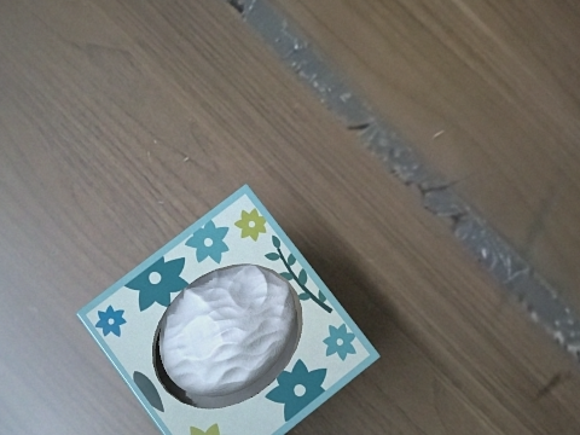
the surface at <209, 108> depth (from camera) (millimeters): 786
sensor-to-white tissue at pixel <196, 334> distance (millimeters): 629
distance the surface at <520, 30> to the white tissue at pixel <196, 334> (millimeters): 310
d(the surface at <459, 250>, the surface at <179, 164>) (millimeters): 179
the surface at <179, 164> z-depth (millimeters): 779
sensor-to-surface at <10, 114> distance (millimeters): 783
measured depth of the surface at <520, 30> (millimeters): 798
